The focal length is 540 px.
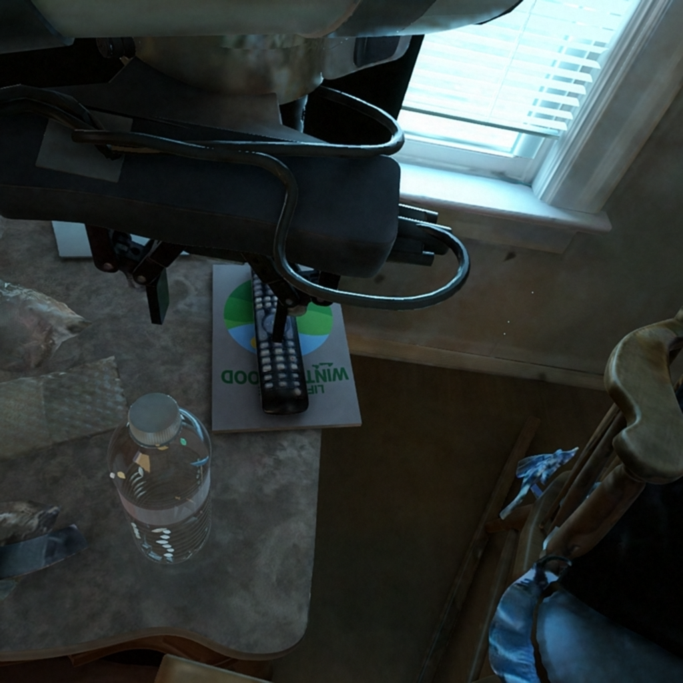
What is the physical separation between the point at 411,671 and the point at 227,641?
2.082 feet

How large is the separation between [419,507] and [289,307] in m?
0.883

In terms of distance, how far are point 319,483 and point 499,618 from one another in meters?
0.551

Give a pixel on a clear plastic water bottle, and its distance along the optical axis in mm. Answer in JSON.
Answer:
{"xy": [167, 521], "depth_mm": 369}

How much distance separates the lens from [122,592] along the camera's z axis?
1.424 feet

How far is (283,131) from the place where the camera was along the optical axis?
195mm

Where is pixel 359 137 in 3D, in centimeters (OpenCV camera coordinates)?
(2.1, -24.7, 65.5)

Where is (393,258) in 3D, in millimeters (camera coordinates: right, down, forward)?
(18, -29, 190)

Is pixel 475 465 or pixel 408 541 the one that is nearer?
pixel 408 541

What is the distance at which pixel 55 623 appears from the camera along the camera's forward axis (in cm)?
41.3

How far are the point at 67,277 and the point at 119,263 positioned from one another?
0.359 m

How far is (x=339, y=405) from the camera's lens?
572mm

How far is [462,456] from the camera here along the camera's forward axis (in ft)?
3.958

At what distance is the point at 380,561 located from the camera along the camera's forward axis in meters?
1.032

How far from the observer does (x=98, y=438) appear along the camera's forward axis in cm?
50.9

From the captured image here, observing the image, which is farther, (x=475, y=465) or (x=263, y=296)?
(x=475, y=465)

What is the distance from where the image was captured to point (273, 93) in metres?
0.208

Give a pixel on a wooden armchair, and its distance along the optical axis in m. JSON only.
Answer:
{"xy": [646, 429], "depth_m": 0.470}

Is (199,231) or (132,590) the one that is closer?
(199,231)
